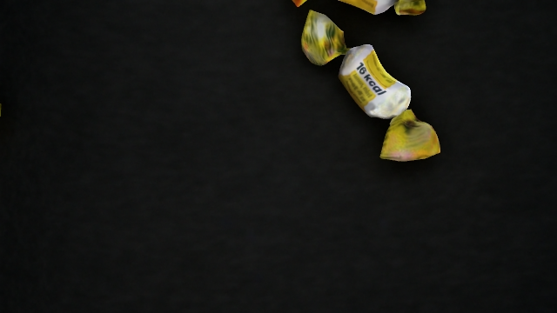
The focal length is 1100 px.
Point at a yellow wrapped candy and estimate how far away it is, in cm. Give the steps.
Pixel: (382, 94)
Edges: (312, 10), (421, 159)
Size in the image = sqrt((421 - 312)**2 + (159 - 10)**2) = 185 px
Real size ~ 5.9 cm
Depth = focal length * real size / size in the image = 1100 * 5.9 / 185 = 35.1 cm
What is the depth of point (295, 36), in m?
0.358
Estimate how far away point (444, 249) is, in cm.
35.1
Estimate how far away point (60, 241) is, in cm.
34.5
